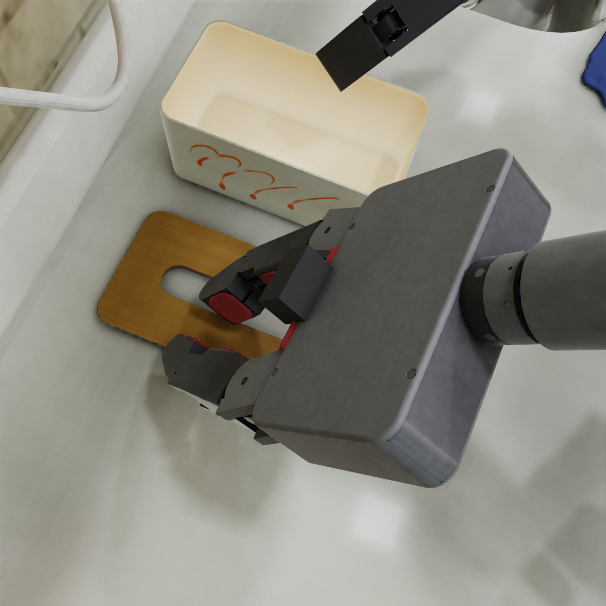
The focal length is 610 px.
- nearest to cam (the point at (273,170)|the white power cable at (122,83)): The white power cable at (122,83).
- the point at (267,191) ↔ the white power cable at (122,83) distance: 222mm.
- lens-to-point at (237,353) distance: 413mm.
- direct distance the point at (425,368)–the point at (428,108): 363mm.
- 3D dist the point at (237,353) to the point at (187,348): 76mm.
- camera depth of the point at (267,191): 572mm.
- which farther the point at (187,348) vs the point at (216,391): The point at (187,348).
- nearest to cam (the point at (425,368)|the point at (428,108)): The point at (425,368).
